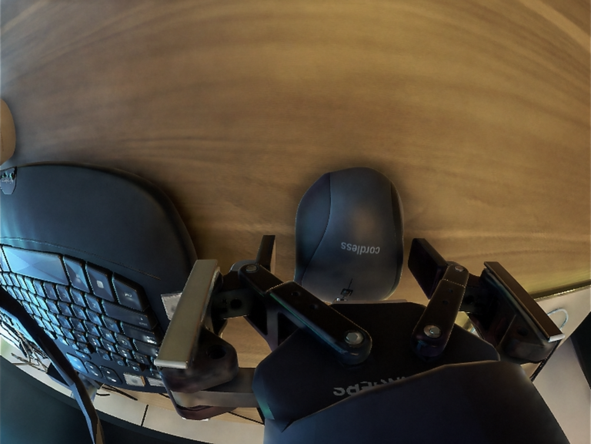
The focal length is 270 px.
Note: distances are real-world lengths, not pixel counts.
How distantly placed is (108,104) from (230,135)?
82 millimetres

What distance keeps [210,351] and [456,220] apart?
0.173 metres

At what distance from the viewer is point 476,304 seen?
0.359ft

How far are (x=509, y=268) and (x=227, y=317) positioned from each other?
244 millimetres

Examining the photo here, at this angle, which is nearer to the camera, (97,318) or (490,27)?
(490,27)

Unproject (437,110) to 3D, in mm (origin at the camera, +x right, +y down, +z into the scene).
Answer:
(79, -62, 128)

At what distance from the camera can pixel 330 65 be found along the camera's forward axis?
118mm

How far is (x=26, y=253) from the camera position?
0.497 feet

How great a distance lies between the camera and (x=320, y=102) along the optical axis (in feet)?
0.425

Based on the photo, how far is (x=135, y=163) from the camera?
5.83 inches

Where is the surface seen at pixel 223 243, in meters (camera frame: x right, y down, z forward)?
(-0.050, 0.015, 0.182)

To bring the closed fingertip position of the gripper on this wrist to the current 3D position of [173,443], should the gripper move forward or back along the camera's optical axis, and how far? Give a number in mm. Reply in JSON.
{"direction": "forward", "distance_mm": 58}

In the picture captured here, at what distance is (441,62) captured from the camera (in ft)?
0.368

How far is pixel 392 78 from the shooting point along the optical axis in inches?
4.73

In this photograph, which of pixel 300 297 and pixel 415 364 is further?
pixel 300 297

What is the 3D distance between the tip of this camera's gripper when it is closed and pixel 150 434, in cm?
33.8

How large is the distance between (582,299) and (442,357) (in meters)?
0.388

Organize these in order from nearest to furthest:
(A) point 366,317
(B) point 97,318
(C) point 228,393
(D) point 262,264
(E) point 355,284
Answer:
(C) point 228,393
(A) point 366,317
(D) point 262,264
(E) point 355,284
(B) point 97,318

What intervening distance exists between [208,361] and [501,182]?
19.8cm

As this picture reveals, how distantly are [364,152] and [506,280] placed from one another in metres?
0.100

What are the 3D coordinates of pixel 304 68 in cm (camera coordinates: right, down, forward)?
(0.4, -7.6, 12.0)

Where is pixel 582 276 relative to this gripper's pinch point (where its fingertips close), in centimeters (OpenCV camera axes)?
(35.5, 6.0, 3.8)

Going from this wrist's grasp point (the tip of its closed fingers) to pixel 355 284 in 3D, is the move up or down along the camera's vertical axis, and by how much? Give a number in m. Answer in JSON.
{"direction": "down", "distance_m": 0.022}

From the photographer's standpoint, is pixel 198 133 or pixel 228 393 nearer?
pixel 228 393

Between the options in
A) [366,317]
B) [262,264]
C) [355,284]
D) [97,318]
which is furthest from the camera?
[97,318]

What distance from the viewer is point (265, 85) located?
125mm

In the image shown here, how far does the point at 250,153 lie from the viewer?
0.146m
